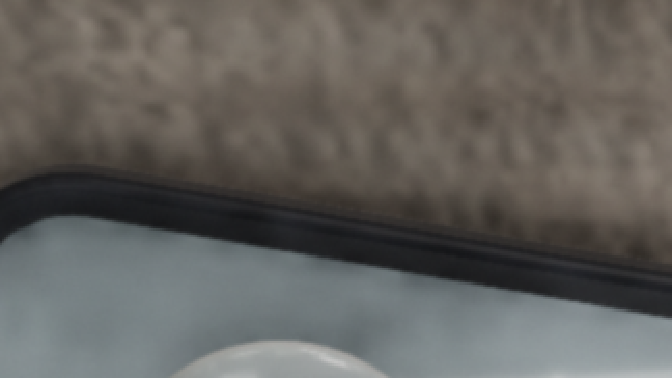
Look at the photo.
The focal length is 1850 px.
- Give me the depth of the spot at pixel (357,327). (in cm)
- Looks like 18.3 centimeters.
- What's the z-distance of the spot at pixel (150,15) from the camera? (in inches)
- Roughly 7.0 inches.
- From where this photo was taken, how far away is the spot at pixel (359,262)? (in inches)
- The camera is 7.1 inches from the spot at pixel (359,262).
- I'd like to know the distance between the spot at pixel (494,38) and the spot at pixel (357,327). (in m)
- Roughly 0.031 meters in a straight line.
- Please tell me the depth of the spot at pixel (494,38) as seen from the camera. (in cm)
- 18.0 centimeters from the camera.
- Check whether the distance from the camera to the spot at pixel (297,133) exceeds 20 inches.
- No.
